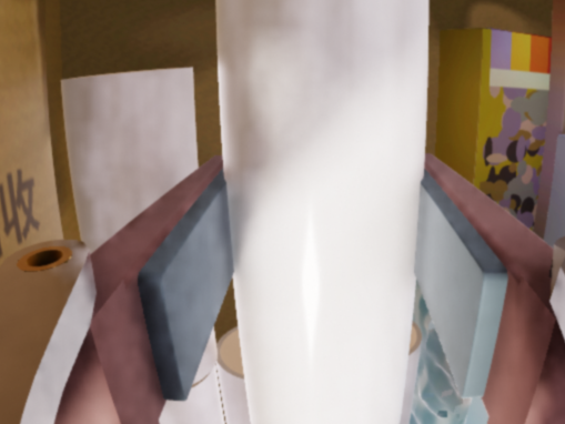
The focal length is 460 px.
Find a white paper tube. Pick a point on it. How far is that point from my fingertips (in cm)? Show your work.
Where the fingertips would meet: pixel (323, 198), depth ≈ 10.9 cm
White paper tube: pixel (315, 160), depth ≈ 7.3 cm
Ahead = object depth − fingertip depth = 7.3 − 10.9 = -3.6 cm
Right of the fingertips ≈ -0.2 cm
Down from the fingertips ≈ -0.5 cm
Straight-line distance = √(ahead² + right² + down²) = √((-3.6)² + (-0.2)² + (-0.5)²) = 3.6 cm
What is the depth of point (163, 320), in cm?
5.2
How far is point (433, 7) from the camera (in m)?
0.164
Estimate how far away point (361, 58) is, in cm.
6.8
